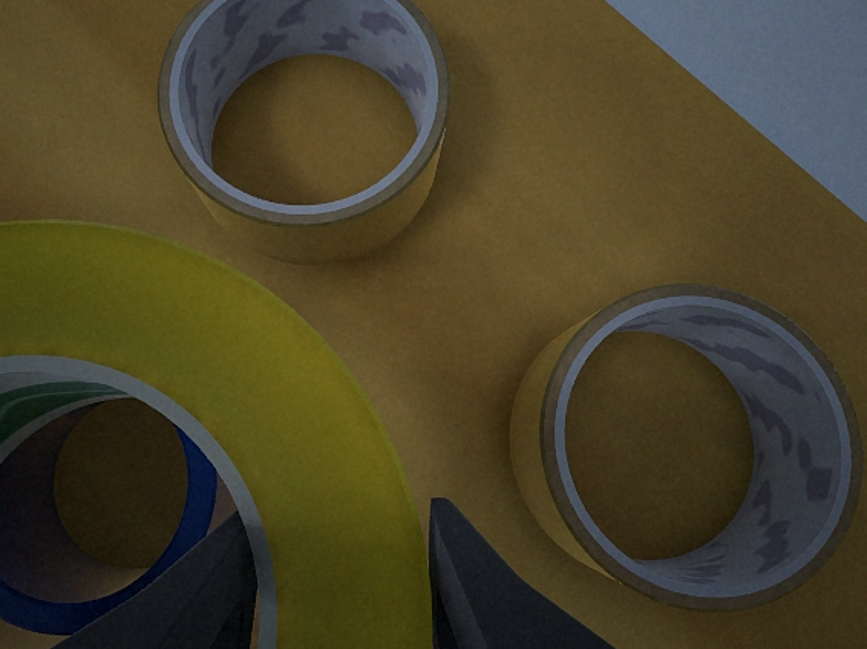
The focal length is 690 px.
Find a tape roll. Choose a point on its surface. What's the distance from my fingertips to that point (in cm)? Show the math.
Where the fingertips would meet: at (342, 535), depth: about 11.9 cm
Tape roll: at (236, 11), depth: about 22.6 cm
Forward = object depth - fingertip depth = 22.6 - 11.9 = 10.7 cm
Right of the fingertips: about -4.0 cm
Down from the fingertips: about -13.6 cm
Total distance = sqrt(forward^2 + right^2 + down^2) = sqrt(10.7^2 + (-4.0)^2 + (-13.6)^2) = 17.8 cm
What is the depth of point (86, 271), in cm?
11.6
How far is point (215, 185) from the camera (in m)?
0.207
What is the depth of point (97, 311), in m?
0.115
